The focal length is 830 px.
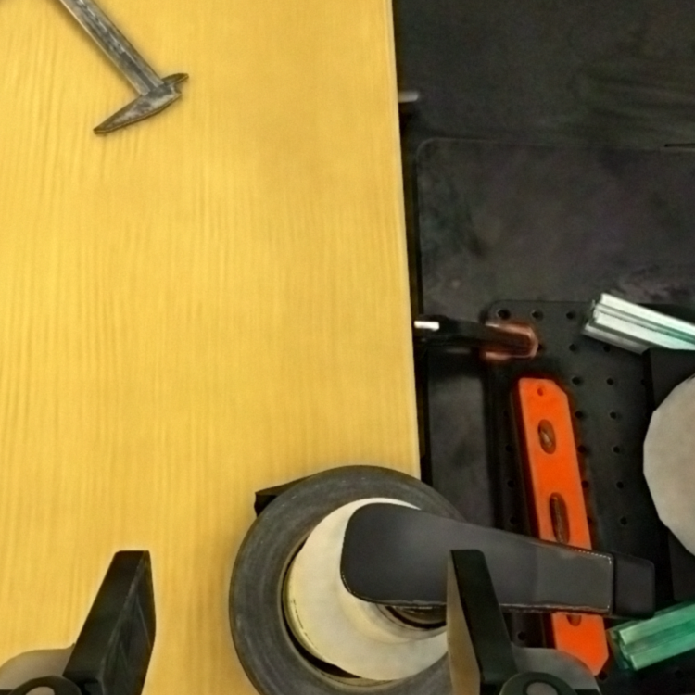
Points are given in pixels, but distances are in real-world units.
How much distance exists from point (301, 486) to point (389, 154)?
232 millimetres

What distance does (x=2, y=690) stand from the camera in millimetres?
130

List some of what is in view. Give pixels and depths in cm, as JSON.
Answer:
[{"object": "orange spirit level", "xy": [549, 518], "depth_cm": 54.4}]

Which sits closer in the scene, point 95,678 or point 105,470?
point 95,678

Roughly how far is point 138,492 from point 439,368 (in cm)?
25.7

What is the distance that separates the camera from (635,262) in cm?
66.4

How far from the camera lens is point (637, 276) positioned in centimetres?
66.0

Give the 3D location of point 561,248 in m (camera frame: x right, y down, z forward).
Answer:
(0.167, -0.077, 0.660)

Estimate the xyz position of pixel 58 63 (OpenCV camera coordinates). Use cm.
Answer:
(-18.2, -17.9, 52.3)

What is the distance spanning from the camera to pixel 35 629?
41.6 centimetres

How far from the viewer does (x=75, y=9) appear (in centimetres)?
52.6

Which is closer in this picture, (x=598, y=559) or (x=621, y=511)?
(x=598, y=559)

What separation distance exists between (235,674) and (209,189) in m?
0.28

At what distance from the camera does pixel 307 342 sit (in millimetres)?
482

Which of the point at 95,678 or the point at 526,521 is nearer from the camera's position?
the point at 95,678

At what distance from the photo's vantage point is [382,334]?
489mm

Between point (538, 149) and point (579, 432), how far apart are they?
239mm

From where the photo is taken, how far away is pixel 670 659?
0.56 m
